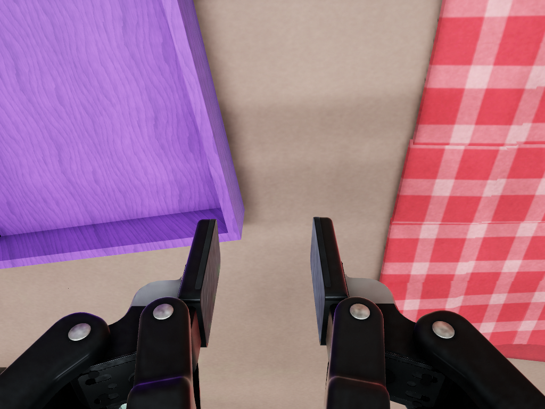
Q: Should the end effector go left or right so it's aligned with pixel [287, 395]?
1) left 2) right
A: 2) right
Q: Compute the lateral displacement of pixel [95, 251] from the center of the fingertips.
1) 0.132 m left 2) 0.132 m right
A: 1) 0.132 m left
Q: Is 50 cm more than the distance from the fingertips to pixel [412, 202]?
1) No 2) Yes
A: 2) Yes
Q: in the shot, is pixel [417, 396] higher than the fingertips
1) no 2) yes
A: 1) no
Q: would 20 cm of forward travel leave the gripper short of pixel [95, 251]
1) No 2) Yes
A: 1) No
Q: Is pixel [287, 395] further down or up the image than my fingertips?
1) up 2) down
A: 2) down
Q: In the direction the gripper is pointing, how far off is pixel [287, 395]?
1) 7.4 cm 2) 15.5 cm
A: 2) 15.5 cm
